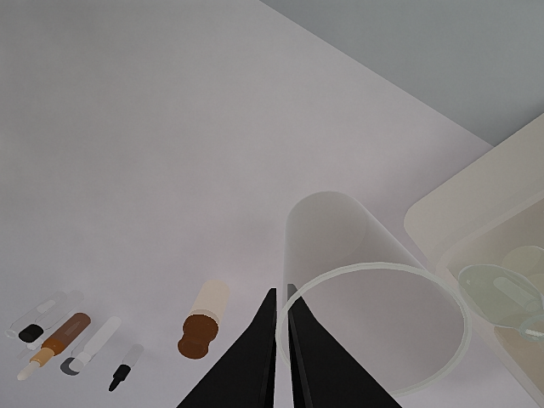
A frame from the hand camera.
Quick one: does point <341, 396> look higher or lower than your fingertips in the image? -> lower
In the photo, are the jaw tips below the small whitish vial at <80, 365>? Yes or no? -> no
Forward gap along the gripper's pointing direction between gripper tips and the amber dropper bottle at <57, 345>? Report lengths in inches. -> 4.2 inches
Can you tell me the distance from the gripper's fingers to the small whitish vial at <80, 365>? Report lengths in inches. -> 13.3 inches
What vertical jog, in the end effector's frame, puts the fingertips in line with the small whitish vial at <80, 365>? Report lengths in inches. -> down: 8.1 inches
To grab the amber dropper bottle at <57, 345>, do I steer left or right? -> left
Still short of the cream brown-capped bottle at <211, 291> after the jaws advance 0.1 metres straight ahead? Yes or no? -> yes
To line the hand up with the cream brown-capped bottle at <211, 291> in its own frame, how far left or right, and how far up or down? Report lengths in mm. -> left: 89 millimetres, then down: 119 millimetres
